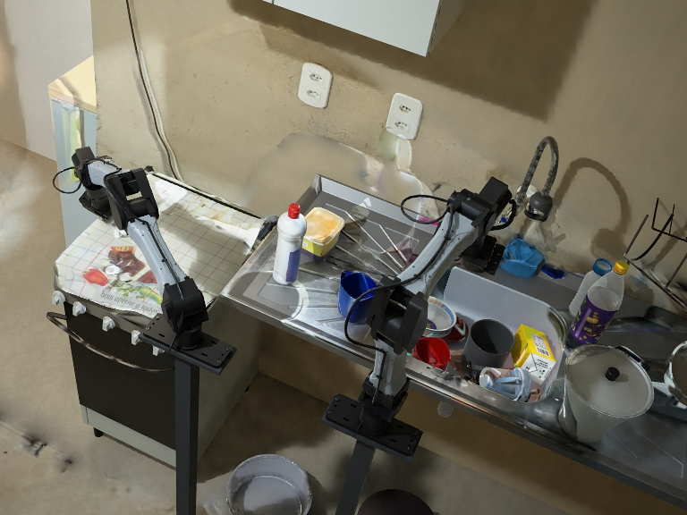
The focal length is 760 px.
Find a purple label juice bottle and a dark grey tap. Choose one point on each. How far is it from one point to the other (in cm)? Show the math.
Purple label juice bottle: at (611, 289), depth ≈ 175.9 cm
Dark grey tap: at (537, 206), depth ≈ 173.3 cm
Difference across the image ≈ 25.9 cm
Depth difference = 175.9 - 173.3 = 2.6 cm
Straight-line distance = sqrt(difference across the image^2 + depth difference^2) = sqrt(25.9^2 + 2.6^2) = 26.0 cm
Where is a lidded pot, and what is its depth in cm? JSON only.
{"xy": [606, 367], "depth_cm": 164.5}
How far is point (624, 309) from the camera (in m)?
2.04
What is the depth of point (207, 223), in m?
2.21
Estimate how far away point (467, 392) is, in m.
1.76
